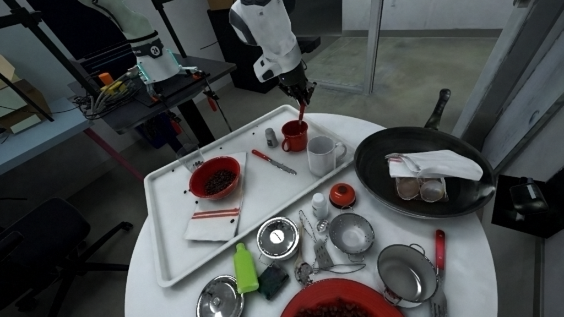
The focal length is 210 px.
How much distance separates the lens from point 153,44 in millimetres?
833

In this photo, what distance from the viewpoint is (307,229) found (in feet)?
1.729

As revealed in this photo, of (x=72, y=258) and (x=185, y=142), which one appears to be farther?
(x=185, y=142)

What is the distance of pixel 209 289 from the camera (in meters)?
0.441

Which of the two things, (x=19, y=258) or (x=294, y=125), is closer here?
(x=294, y=125)

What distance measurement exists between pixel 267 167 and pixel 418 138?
485 mm

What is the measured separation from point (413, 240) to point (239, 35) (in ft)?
2.100

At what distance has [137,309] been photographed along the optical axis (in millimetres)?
471

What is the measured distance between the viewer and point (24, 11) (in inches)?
26.86

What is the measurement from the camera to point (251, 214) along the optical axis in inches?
22.95

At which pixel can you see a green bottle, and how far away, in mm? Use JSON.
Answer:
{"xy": [248, 280], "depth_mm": 431}

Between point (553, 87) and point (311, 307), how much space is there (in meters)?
1.253

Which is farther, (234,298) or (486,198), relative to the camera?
(486,198)

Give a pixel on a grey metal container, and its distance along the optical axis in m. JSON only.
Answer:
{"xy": [405, 264], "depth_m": 0.430}

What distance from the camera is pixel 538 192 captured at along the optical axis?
1.689ft

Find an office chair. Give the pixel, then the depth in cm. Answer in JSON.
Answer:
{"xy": [24, 260], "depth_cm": 98.3}

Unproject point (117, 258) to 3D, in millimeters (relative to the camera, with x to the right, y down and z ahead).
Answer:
(-1125, 682, 1400)

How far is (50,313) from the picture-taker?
1.113 m

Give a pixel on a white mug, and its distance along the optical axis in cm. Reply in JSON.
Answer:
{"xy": [326, 160], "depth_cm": 58.0}

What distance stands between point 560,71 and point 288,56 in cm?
116.0

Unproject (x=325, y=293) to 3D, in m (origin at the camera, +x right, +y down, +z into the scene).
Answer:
(0.086, 0.268, 0.409)
